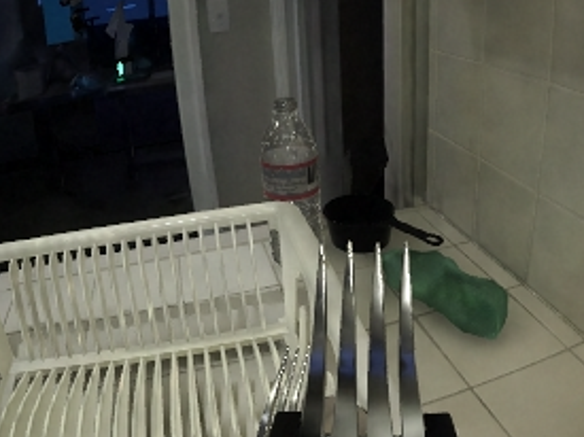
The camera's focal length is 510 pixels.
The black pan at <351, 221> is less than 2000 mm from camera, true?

yep

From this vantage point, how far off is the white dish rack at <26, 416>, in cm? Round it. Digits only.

37

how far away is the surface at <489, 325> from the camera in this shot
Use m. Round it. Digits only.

0.43

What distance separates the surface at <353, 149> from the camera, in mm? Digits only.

663

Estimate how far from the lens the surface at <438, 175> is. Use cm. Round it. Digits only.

67

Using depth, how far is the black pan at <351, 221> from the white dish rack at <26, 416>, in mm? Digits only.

462

